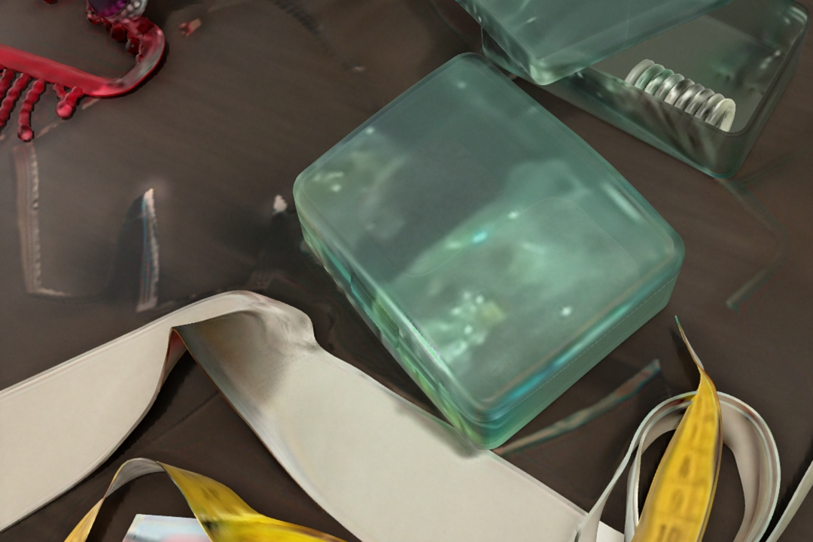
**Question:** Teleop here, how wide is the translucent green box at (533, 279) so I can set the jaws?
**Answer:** 0.097m

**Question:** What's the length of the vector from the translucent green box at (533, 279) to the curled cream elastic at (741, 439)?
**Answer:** 0.083m

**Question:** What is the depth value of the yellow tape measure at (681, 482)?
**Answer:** 0.325m

